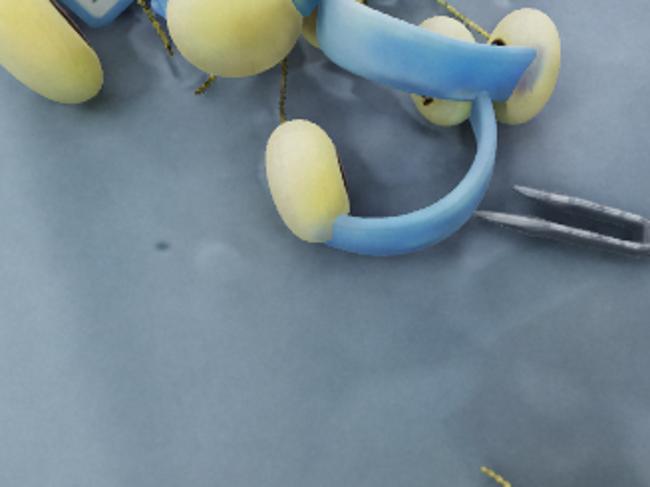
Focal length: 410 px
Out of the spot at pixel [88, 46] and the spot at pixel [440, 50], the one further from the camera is the spot at pixel [88, 46].
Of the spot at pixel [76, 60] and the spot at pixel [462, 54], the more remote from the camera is the spot at pixel [76, 60].
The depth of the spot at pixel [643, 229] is 16.4 cm.
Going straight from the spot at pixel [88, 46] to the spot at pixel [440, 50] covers 12.9 cm.
